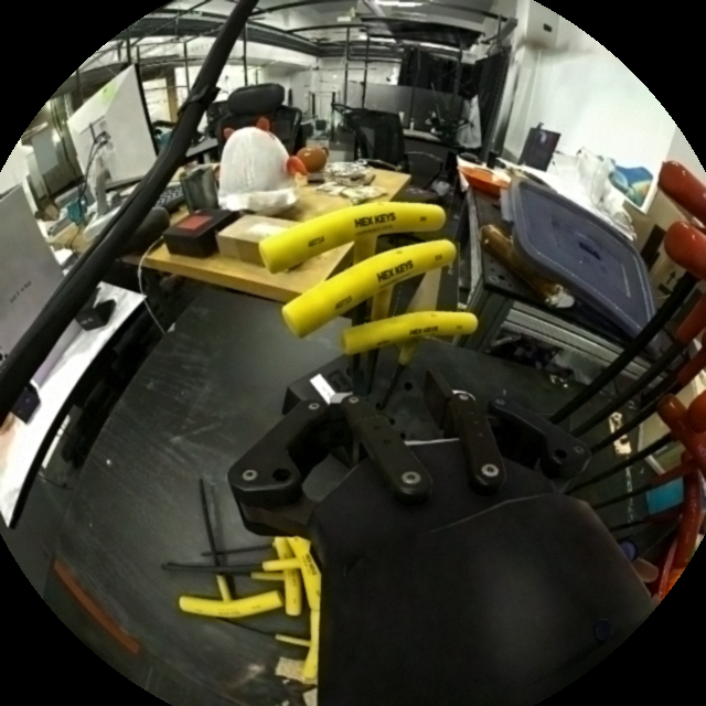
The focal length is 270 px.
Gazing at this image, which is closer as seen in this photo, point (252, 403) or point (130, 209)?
point (130, 209)

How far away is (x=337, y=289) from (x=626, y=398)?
0.204 meters

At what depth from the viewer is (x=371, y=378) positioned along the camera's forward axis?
0.243 metres

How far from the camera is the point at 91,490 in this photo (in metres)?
0.194

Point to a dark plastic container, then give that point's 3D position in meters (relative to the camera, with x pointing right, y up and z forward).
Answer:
[622,288], at (0.477, 0.114, 0.305)

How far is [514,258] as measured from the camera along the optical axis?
13.00 inches

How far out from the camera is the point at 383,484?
7.6cm

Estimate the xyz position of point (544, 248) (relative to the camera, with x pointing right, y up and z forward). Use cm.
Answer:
(27.1, 14.8, 30.1)

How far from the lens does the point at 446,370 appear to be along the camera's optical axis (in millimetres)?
333

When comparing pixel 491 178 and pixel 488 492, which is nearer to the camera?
pixel 488 492

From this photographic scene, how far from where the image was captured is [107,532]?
17.0 centimetres

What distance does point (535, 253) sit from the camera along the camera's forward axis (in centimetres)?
27.8

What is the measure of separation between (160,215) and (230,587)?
68.0 cm

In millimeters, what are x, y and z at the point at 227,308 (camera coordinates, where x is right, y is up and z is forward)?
(-192, 68, 385)

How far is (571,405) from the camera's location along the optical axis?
0.584 feet

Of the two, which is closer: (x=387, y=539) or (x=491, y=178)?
(x=387, y=539)

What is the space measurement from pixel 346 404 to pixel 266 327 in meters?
0.277

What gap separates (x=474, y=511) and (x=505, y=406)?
6.8 centimetres

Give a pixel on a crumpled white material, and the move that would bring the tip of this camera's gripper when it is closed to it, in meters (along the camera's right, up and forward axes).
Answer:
[596, 180], offset (0.485, 0.383, 0.154)
